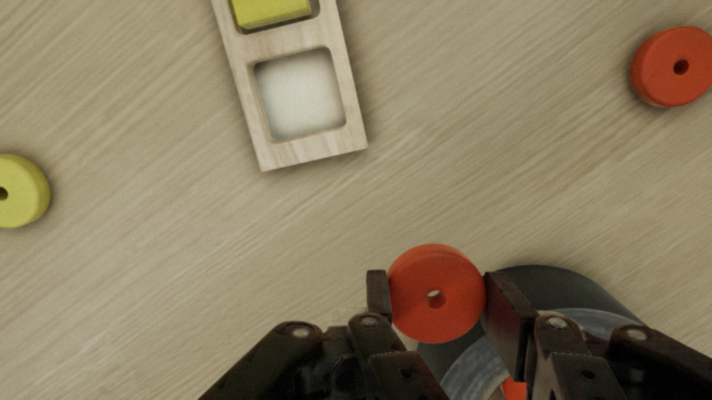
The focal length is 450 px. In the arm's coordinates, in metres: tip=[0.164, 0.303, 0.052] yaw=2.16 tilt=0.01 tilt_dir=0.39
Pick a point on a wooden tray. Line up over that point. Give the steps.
Wooden tray: at (290, 56)
Where the gripper would land: (408, 230)
Offset right in the image ≈ -0.061 m
Offset up in the image ≈ 0.089 m
Image right, in the arm's axes = (cos(yaw), sin(yaw)) = (cos(2.16), sin(2.16)) = (-0.556, 0.831)
Image up, in the arm's axes = (-sin(yaw), cos(yaw)) = (-0.831, -0.556)
Move = offset right × image right + offset up × image up = -0.061 × (-0.556, 0.831) + 0.089 × (-0.831, -0.556) = (-0.040, -0.100) m
Target = tip + move = (0.164, 0.303) + (-0.040, -0.100) = (0.124, 0.203) m
Distance to move = √((-0.040)² + (-0.100)²) = 0.108 m
Lined up before the move (within 0.02 m)? 0.108 ≥ 0.02, so no
